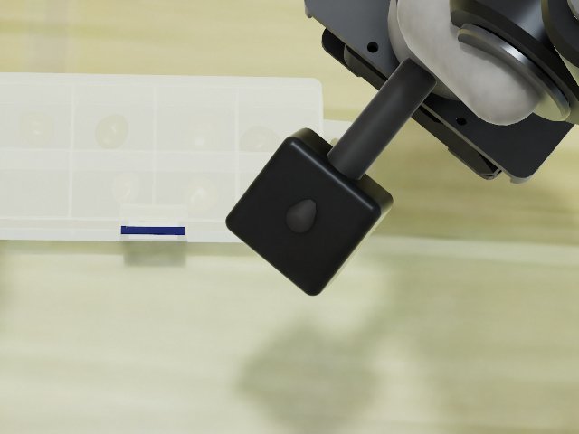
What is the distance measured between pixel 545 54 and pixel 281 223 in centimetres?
14.3

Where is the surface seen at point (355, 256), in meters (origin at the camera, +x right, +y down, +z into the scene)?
(0.027, 0.016, 0.869)

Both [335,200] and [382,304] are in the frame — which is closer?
[335,200]

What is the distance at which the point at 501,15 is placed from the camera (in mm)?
610

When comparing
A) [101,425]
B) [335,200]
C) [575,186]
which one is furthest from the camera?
[575,186]

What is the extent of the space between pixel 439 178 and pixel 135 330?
0.472 feet

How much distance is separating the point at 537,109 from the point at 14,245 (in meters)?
0.292

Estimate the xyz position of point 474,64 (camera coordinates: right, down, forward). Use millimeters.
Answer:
(55, -45, 628)

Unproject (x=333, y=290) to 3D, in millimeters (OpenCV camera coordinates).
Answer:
(18, 30, 862)

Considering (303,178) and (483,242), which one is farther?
(483,242)

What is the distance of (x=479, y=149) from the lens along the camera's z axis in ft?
2.399

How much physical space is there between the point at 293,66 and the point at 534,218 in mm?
121

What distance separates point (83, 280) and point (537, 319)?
0.186 metres

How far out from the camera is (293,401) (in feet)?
2.762

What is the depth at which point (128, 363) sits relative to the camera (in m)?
0.844

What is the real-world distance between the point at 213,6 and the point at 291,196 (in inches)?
8.51

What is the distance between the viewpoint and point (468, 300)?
86.4 centimetres

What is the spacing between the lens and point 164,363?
33.26 inches

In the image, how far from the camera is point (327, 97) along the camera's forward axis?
35.32 inches

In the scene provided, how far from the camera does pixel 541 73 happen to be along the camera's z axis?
2.014ft

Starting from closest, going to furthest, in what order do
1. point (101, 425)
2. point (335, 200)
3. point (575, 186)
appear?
point (335, 200)
point (101, 425)
point (575, 186)

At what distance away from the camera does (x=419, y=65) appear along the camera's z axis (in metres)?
0.708

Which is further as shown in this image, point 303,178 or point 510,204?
point 510,204
